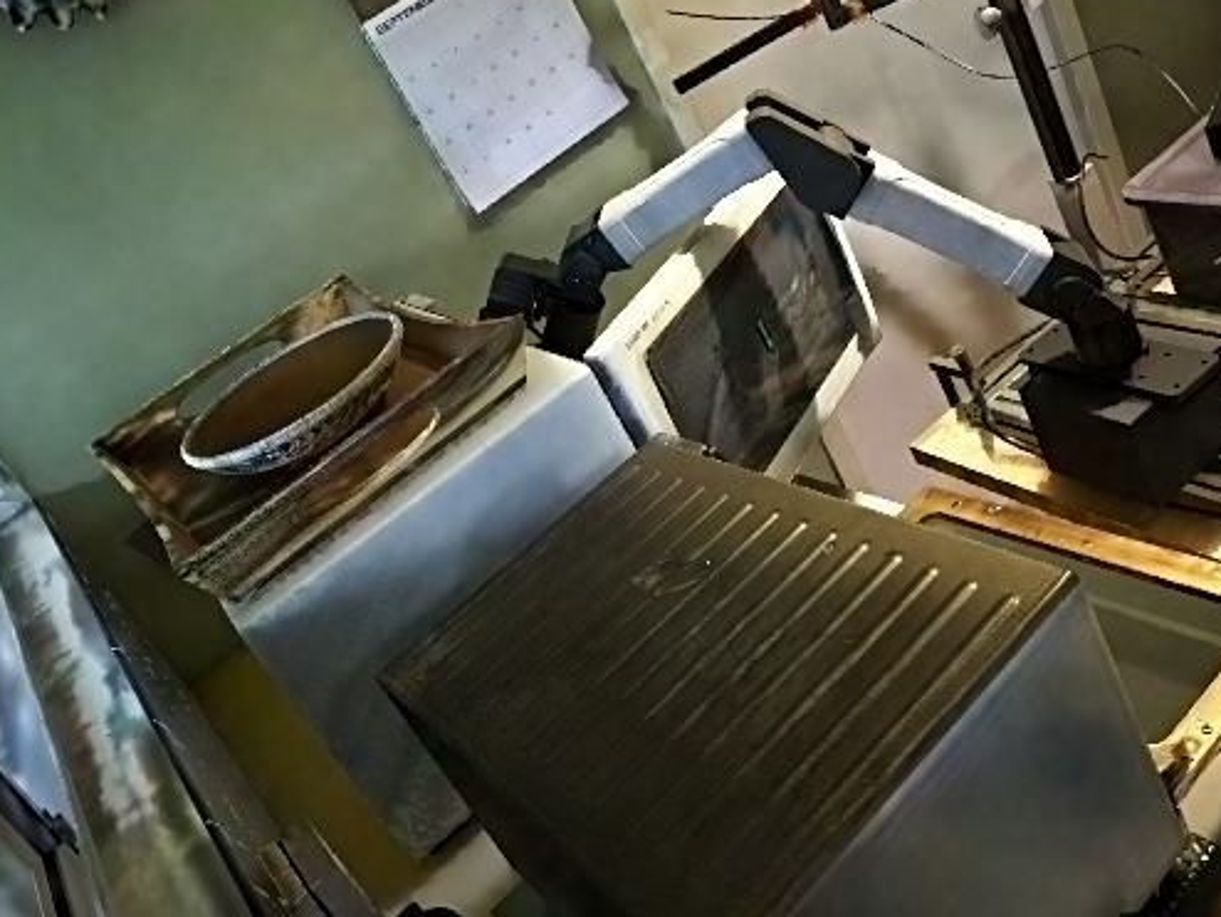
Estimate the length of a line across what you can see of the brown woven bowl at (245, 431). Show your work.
Actual size: about 23.3 cm
Opposite edges: (193, 466), (402, 336)
Size in pixels = sqrt((402 - 193)^2 + (466 - 336)^2) = 246 px
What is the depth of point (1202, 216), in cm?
131.9
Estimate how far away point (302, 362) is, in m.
1.304
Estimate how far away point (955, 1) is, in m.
2.140
